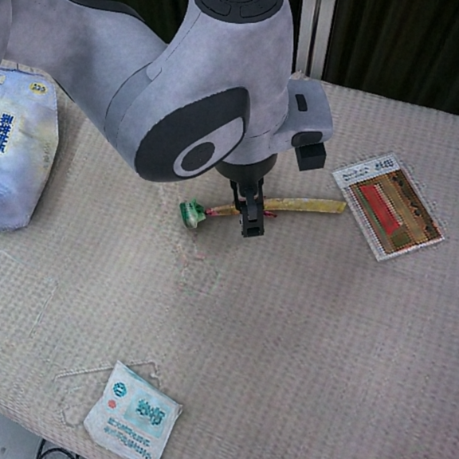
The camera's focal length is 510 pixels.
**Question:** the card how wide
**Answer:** 0.088 m

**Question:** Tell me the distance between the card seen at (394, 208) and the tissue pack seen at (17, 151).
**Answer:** 0.519 m

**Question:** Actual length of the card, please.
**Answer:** 0.138 m

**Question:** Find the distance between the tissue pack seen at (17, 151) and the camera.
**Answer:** 0.714 m

